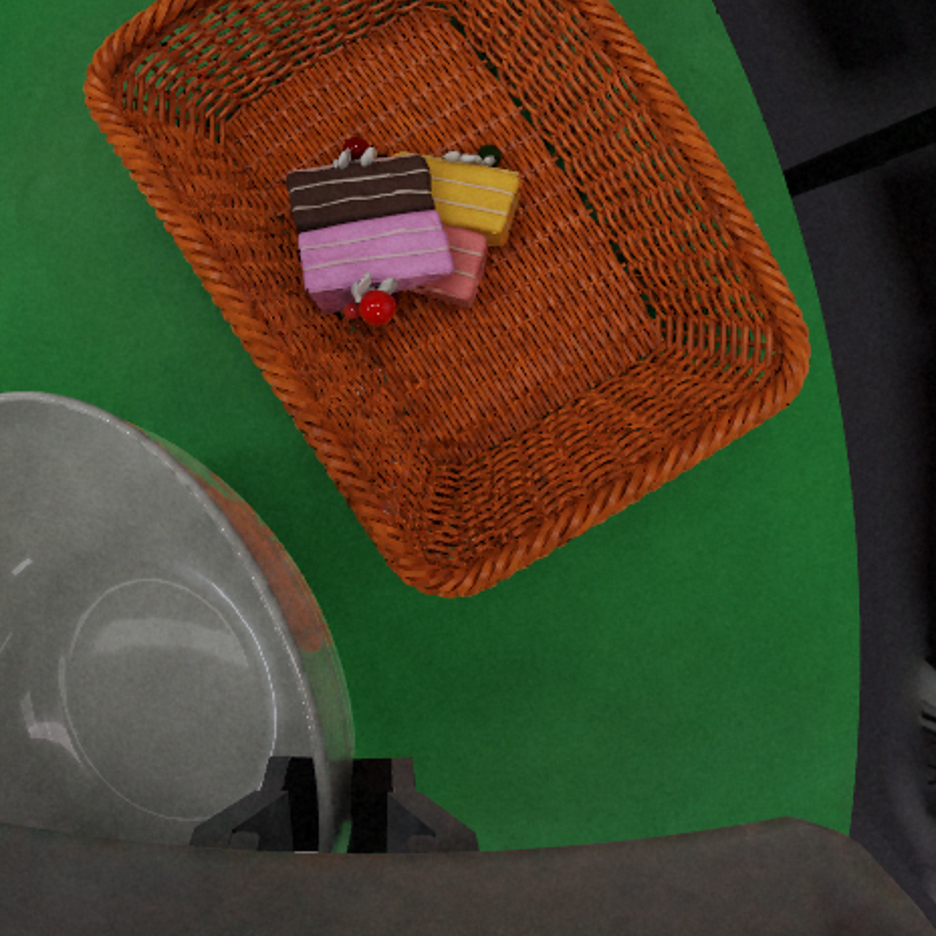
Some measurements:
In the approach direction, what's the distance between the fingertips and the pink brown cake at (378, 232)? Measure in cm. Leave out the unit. 16.2
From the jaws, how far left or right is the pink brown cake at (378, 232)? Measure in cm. right: 0.9
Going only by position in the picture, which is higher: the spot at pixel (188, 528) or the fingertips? the spot at pixel (188, 528)
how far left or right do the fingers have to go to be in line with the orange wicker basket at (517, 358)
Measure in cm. right: 8.0
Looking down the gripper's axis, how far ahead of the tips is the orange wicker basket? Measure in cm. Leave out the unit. 19.7
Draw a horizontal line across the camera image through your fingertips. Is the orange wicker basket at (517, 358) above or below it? above
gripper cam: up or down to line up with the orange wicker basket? up
